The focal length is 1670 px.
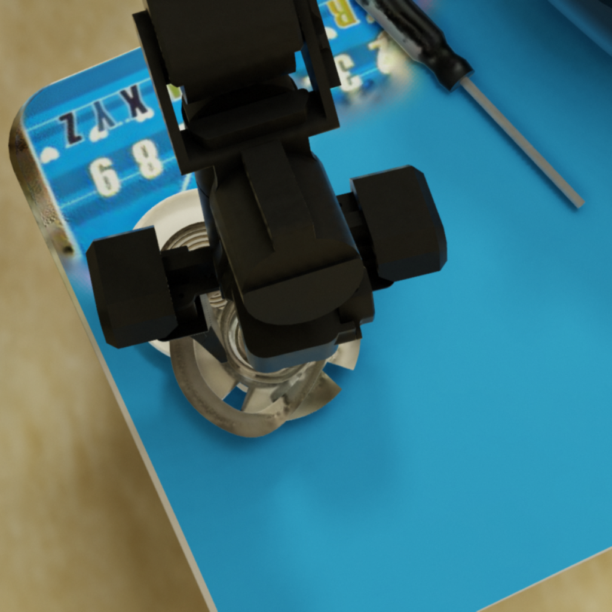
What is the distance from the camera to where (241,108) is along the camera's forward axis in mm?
760

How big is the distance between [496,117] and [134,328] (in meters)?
0.286

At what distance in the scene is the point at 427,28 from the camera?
3.351 feet

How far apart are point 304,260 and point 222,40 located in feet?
0.338

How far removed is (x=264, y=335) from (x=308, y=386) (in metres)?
0.136

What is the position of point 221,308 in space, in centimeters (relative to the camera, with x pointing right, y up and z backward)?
(-5.1, -0.2, -100.0)

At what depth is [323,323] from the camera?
0.825 meters

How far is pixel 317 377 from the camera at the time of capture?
38.06 inches

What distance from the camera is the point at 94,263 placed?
0.880 meters

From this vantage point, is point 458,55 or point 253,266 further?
point 458,55

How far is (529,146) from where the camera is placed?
1.016m

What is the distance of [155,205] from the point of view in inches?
39.47

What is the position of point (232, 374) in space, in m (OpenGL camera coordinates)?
(-0.042, -0.040, -0.965)

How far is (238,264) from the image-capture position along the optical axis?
747 mm

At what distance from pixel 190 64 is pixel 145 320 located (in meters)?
0.178

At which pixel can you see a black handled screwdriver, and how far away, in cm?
[431, 44], 102.0 cm

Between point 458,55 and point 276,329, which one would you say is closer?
point 276,329
